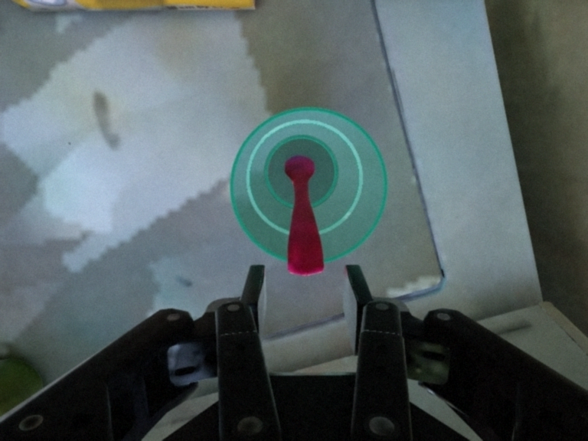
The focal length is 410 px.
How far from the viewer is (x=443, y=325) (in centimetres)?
12.3

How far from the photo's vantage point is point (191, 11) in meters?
0.335

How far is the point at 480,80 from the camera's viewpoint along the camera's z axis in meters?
0.350

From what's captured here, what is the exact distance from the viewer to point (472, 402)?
4.85 inches

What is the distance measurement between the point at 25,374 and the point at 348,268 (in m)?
0.358

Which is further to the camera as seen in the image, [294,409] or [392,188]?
[392,188]

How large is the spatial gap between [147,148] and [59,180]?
0.083m

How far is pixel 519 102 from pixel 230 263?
14.26 inches

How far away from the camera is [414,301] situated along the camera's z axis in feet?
1.262

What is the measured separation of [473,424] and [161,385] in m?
0.094

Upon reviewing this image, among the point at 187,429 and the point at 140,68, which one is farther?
the point at 140,68

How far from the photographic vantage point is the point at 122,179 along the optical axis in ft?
1.175

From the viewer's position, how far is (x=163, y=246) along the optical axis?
1.213 feet

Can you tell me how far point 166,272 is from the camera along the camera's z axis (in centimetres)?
37.4

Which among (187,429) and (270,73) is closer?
(187,429)

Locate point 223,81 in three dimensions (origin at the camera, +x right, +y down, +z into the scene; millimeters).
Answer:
(-60, -117, 345)

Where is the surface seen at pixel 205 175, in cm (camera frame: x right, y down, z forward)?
(-7.7, -3.9, 35.9)
